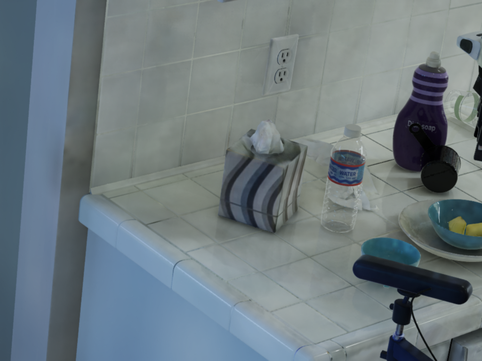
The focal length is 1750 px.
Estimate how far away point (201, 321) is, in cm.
292.9
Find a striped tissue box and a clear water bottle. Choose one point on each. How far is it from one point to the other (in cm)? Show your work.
Striped tissue box: at (272, 167), depth ~ 302.2 cm
Clear water bottle: at (349, 179), depth ~ 304.9 cm
Gap across the image ~ 13.6 cm
Depth gap = 304.9 - 302.2 = 2.7 cm
Straight-line distance = sqrt(gap across the image**2 + depth gap**2) = sqrt(13.6**2 + 2.7**2) = 13.9 cm
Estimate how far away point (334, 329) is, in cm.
279.7
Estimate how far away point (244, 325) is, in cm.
281.1
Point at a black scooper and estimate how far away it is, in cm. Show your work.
Pixel: (445, 168)
Opposite edges: (420, 159), (456, 151)
Size in pixels = sqrt((456 - 420)**2 + (159 - 151)**2) = 37 px
Real size ~ 7.0 cm
Distance = focal length * real size / size in pixels = 1750 * 7.0 / 37 = 331.1 cm
